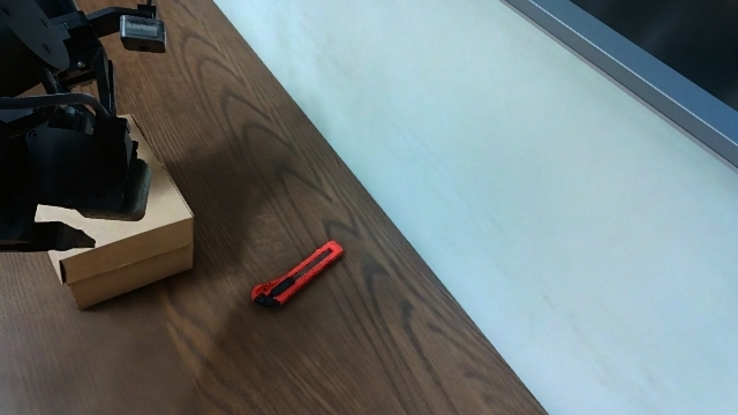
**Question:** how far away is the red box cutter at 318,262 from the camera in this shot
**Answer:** Roughly 67.5 cm.

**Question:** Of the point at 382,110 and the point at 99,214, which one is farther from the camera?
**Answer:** The point at 382,110.

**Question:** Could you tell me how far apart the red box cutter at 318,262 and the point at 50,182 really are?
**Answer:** Roughly 39.0 cm.

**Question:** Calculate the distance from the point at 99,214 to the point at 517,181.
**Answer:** Roughly 41.2 cm.

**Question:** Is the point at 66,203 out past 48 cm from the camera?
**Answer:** No.

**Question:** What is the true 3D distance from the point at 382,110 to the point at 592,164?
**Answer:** Roughly 32.4 cm.

